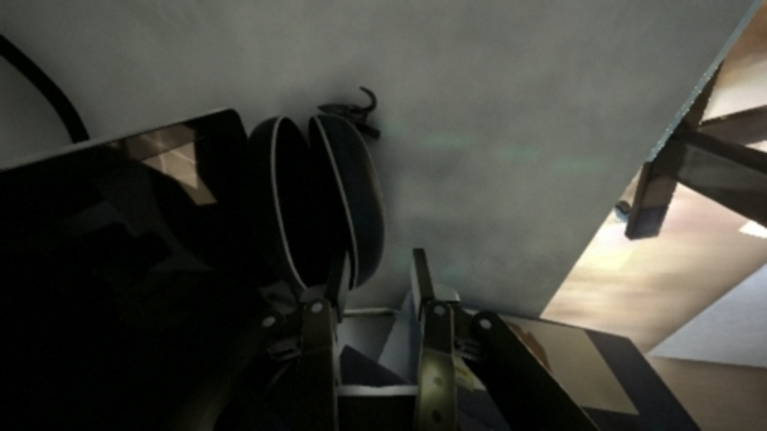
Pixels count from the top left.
<question>Which one is the hand closer to, the spot at (x=211, y=18) or the spot at (x=462, y=222)?
A. the spot at (x=211, y=18) B. the spot at (x=462, y=222)</question>
<answer>B.</answer>
<question>Where does the black case @ (x=295, y=208) sit laterally compared with the fingertips?
A. left: 7.3 cm B. right: 7.3 cm</question>
<answer>A.</answer>
<question>Which way, and how far, should the hand shift sideways to be centered on the spot at (x=668, y=0)?
A. left: 13.9 cm B. right: 13.9 cm</question>
<answer>B.</answer>
